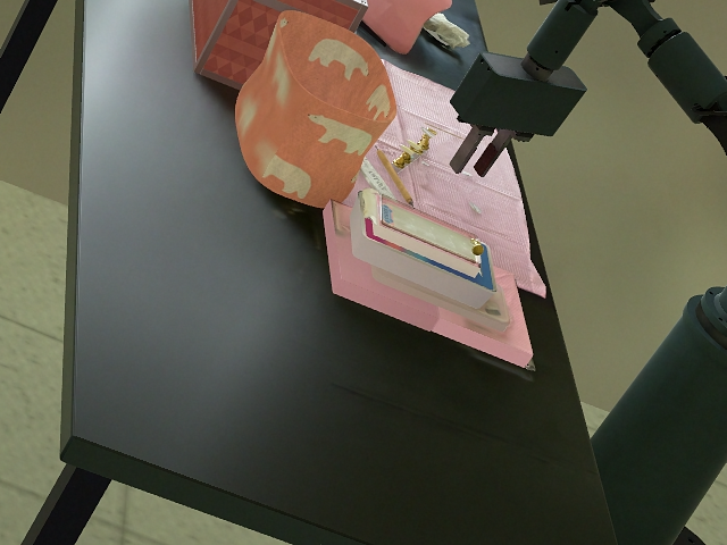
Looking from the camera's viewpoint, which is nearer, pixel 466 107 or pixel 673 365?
pixel 466 107

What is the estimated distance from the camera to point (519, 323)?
279.4 centimetres

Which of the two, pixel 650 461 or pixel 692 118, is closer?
pixel 692 118

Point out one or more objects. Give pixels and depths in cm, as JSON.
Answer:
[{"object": "clear plastic box", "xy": [494, 308], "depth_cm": 276.6}, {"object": "orange bear bag", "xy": [295, 101], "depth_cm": 275.5}, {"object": "small rectangular container", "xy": [423, 224], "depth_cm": 273.6}, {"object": "pink box", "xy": [420, 248], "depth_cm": 270.3}, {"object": "blue lidded plastic box", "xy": [399, 263], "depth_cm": 270.2}]

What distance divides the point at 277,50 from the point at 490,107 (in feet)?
0.88

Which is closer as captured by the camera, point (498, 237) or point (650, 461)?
point (498, 237)

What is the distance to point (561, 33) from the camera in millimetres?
2897

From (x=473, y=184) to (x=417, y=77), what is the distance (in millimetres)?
239

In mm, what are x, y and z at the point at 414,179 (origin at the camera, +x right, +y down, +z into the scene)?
(60, -110, 3002)

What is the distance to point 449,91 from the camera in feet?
10.72

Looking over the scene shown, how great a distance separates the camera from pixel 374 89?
9.476 ft

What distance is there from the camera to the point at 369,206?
8.902 feet

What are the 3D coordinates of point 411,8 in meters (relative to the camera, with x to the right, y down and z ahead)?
(0.063, -0.343, 3.280)

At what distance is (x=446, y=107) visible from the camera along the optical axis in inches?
126.93

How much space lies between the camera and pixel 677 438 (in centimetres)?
323.8

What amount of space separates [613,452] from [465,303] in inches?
24.61

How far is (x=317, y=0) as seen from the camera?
2914mm

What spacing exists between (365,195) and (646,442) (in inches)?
27.86
